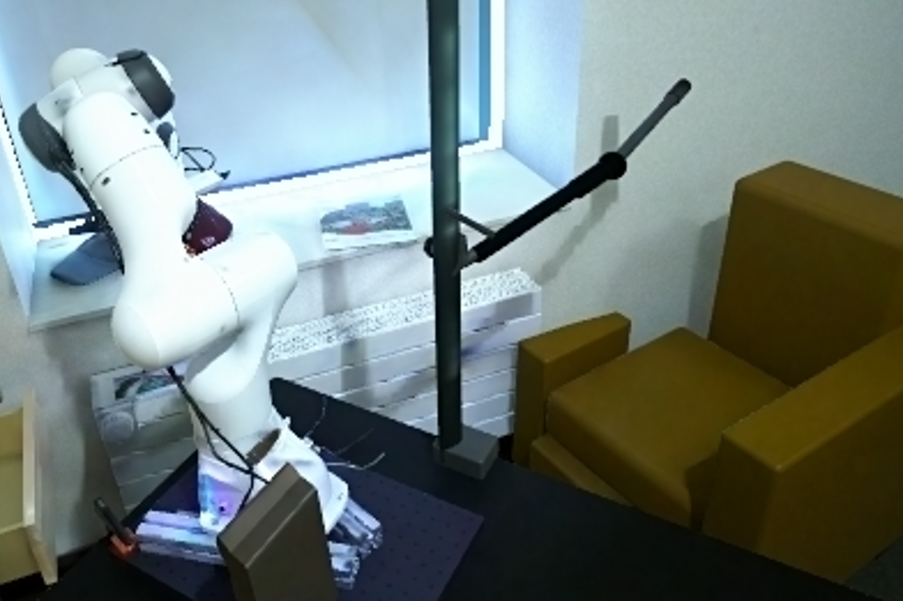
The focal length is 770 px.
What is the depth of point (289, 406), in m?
1.395
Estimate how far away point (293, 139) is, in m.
2.056
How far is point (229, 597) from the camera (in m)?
1.038
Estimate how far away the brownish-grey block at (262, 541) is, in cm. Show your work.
Physical size ≈ 12.0 cm
Endpoints: (218, 550), (324, 529)
Size in pixels = √((324 − 218)² + (550 − 529)²) = 108 px
Distance = focal length × physical size ÷ size in pixels = 770 × 12.0 ÷ 108 = 85.6 cm
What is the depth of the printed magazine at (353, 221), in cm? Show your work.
Physical size ≈ 21.9 cm
Endpoints: (320, 225), (407, 215)
Size in pixels = √((407 − 320)² + (225 − 215)²) = 88 px
Distance = focal length × physical size ÷ size in pixels = 770 × 21.9 ÷ 88 = 191.6 cm
